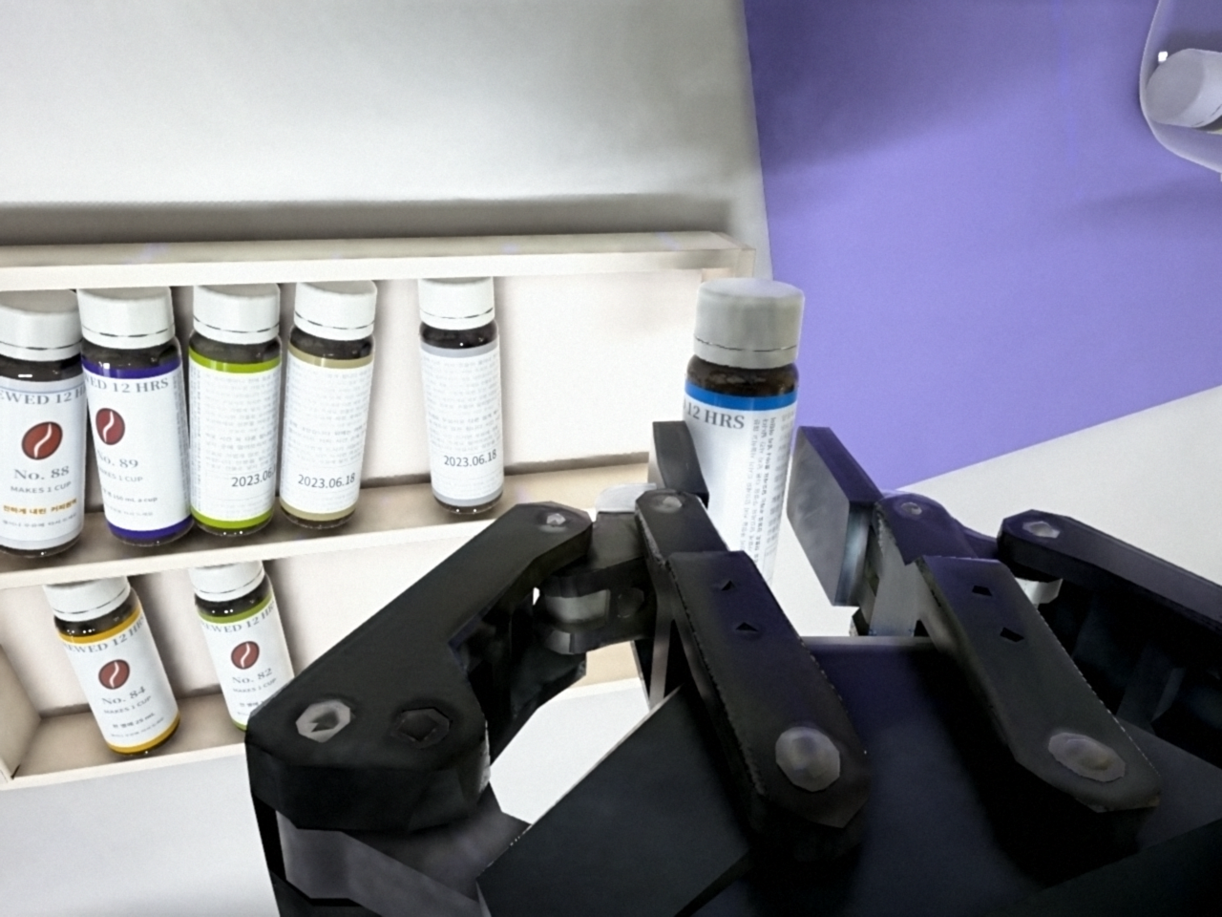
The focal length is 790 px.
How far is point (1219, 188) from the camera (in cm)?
28.7
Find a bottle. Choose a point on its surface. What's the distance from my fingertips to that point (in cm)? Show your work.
Where the fingertips would meet: at (733, 465), depth ≈ 17.0 cm
Bottle: at (470, 452), depth ≈ 24.4 cm
Forward = object depth - fingertip depth = 24.4 - 17.0 = 7.4 cm
Right of the fingertips ≈ -7.0 cm
Down from the fingertips ≈ -0.3 cm
Distance = sqrt(forward^2 + right^2 + down^2) = sqrt(7.4^2 + (-7.0)^2 + (-0.3)^2) = 10.2 cm
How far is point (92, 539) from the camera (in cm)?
24.3
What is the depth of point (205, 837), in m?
0.34
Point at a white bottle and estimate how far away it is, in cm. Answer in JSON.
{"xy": [147, 412], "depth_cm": 21.5}
